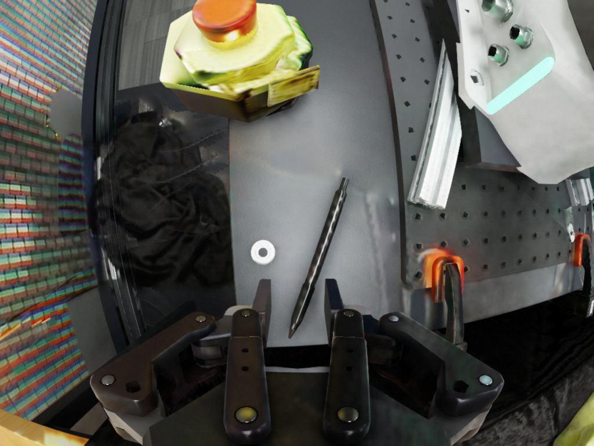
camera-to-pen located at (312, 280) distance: 22.9 centimeters
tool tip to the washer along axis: 7.5 centimeters
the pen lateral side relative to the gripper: right
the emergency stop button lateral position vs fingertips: left: 4.8 centimeters
